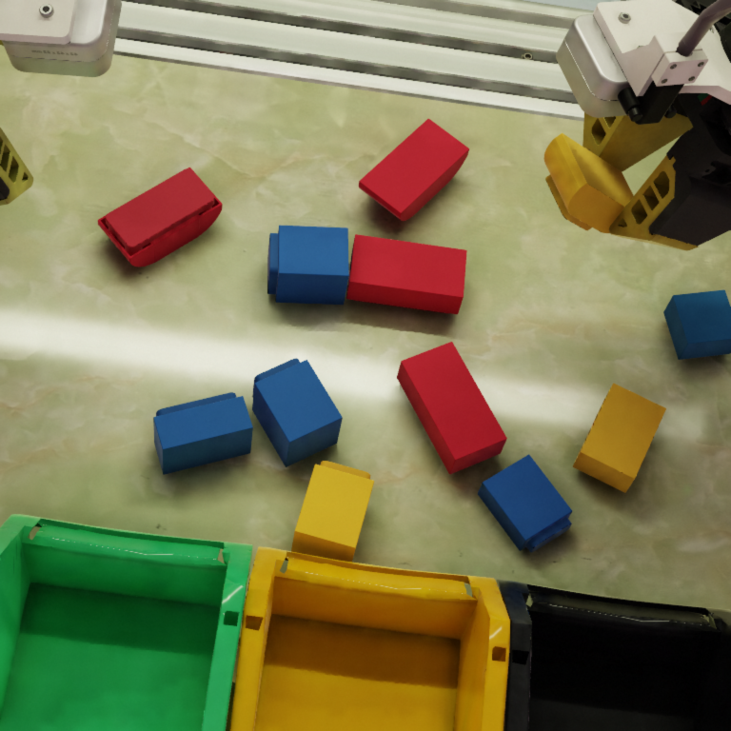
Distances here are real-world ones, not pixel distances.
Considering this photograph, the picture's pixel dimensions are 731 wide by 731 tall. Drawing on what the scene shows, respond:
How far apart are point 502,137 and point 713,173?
22.7cm

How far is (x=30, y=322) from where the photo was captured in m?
0.822

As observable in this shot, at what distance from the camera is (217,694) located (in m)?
0.655

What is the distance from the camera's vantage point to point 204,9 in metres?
0.953

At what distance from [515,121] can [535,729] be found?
0.378m

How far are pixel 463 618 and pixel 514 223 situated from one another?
0.855 feet

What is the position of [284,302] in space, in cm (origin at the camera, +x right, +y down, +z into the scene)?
(-4.6, -3.6, 84.4)

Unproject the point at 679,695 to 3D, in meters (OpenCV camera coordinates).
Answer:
(0.158, 0.167, 0.758)

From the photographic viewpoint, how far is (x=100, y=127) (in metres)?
0.888

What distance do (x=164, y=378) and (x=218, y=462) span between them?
0.058 meters

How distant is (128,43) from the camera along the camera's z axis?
923 mm

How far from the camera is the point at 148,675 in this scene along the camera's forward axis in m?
0.733

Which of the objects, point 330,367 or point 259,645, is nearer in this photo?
point 259,645

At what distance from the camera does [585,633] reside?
73.8 centimetres

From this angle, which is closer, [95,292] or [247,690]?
[247,690]

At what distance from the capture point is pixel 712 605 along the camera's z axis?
786 mm

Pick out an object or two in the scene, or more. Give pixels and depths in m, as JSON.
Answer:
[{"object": "blue toy brick", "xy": [302, 395], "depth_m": 0.783}, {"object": "red toy brick", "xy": [436, 391], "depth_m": 0.801}, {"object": "yellow toy brick", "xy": [582, 193], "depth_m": 0.717}]
